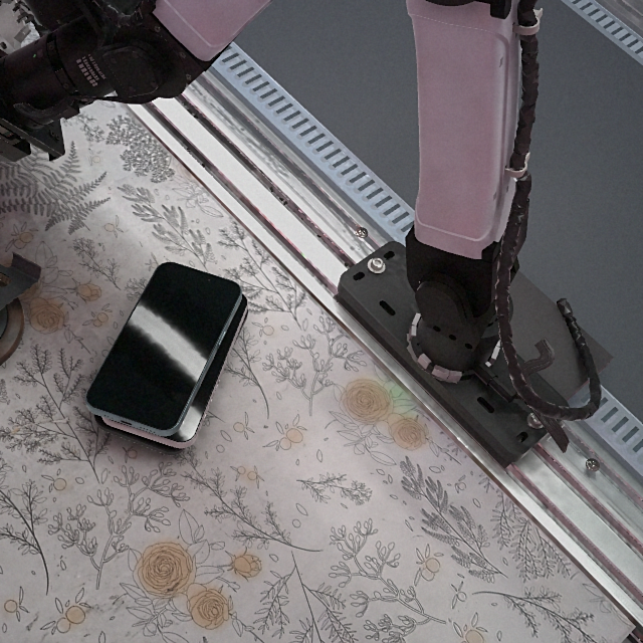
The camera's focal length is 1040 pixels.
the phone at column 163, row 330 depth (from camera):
0.78 m
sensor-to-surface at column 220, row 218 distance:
0.88 m
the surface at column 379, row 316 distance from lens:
0.82 m
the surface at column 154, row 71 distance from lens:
0.67 m
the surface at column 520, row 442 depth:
0.78 m
